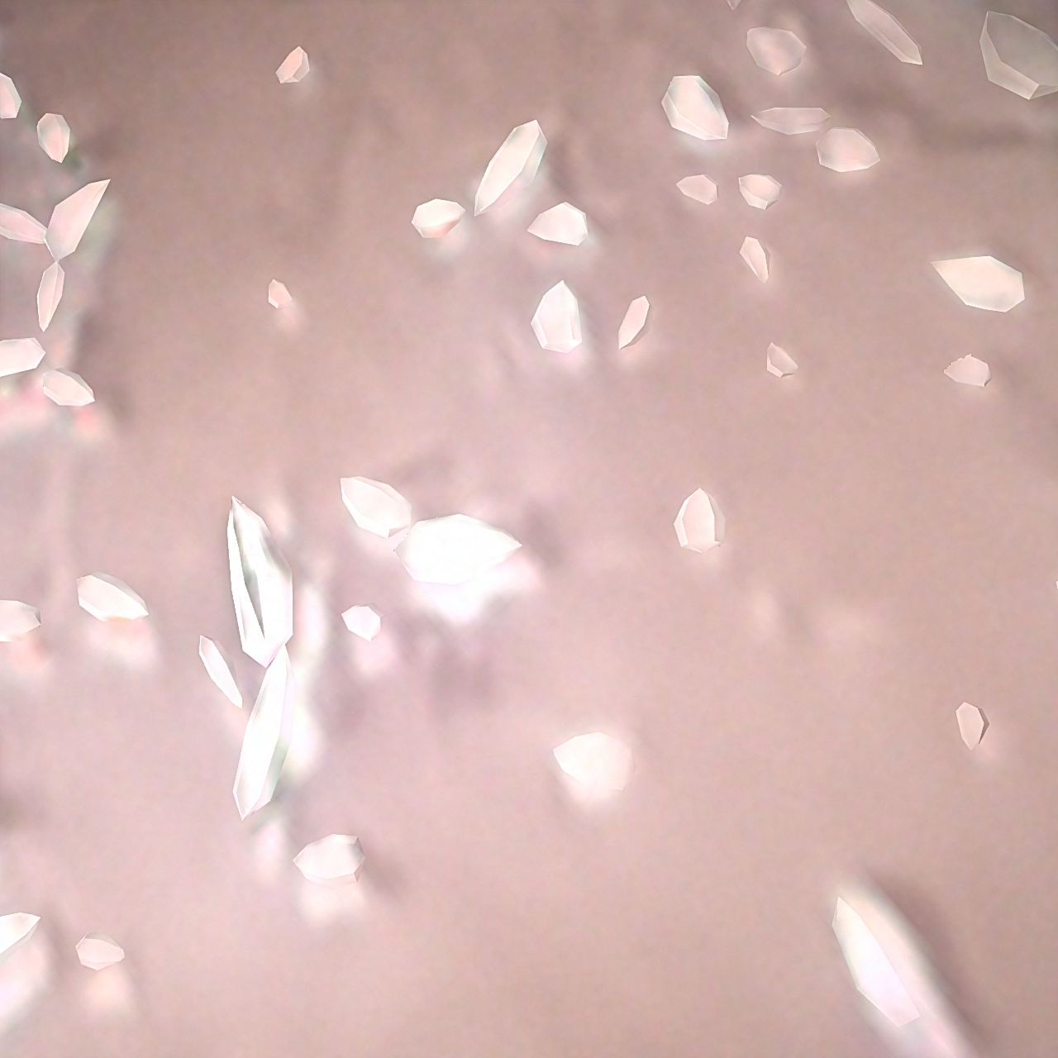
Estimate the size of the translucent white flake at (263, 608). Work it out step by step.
Physical size: about 2.6 cm
Edges: (256, 515), (268, 665)
Apparent size = sqrt((268 - 256)^2 + (665 - 515)^2) = 150 px
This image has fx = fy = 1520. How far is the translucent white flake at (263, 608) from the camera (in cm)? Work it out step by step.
Distance from the camera = focal length * physical size / apparent size = 1520 * 2.6 / 150 = 26.3 cm
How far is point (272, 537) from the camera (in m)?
0.26
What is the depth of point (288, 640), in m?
0.25
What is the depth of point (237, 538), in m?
0.26
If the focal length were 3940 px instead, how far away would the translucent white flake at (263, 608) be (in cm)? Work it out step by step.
Distance from the camera = focal length * physical size / apparent size = 3940 * 2.6 / 150 = 68.3 cm
